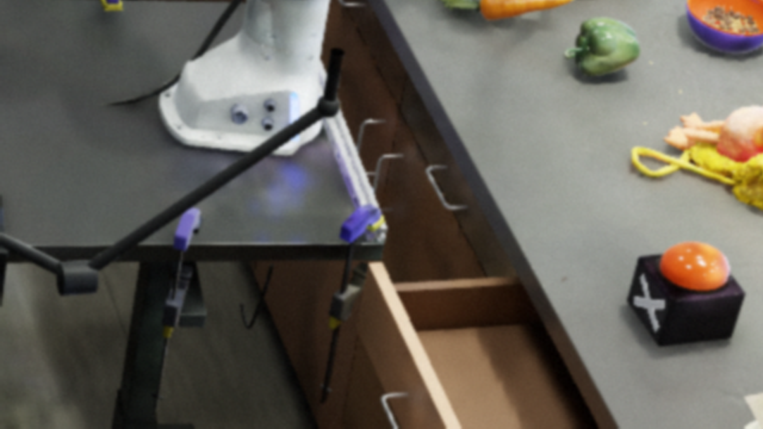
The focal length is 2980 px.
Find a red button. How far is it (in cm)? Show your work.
Position in the image: (691, 278)
Edge pixels: (627, 299), (740, 286)
Size in pixels = √((740 − 627)² + (299 − 286)²) = 114 px
Real size ≈ 15.0 cm
Distance = focal length × real size / size in pixels = 2980 × 15.0 / 114 = 392.1 cm
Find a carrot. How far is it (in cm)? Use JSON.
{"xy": [519, 7], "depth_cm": 430.6}
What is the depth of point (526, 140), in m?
4.09
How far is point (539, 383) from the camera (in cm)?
384.9
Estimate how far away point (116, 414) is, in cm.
434.6
